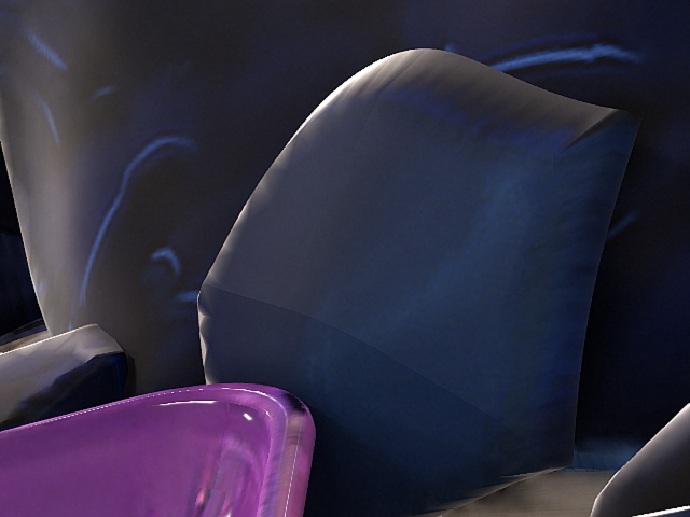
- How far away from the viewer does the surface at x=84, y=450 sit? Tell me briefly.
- Roughly 586mm from the viewpoint.
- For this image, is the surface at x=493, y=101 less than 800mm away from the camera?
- Yep.
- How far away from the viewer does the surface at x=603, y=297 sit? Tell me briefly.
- Depth: 565mm.
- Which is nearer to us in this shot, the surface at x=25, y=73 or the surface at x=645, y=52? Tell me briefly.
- The closer one is the surface at x=645, y=52.
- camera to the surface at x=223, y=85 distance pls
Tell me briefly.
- Maybe 648mm.
